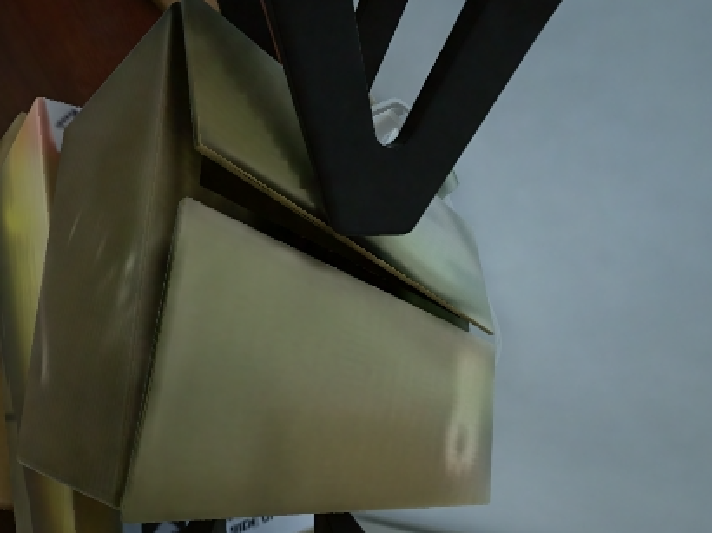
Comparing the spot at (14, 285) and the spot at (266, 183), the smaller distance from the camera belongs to the spot at (266, 183).
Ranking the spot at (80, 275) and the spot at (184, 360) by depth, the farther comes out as the spot at (80, 275).
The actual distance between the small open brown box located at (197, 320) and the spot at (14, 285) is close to 10.7 centimeters.
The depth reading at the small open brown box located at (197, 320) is 5.8 centimeters.
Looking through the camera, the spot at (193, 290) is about 5.8 centimeters away.
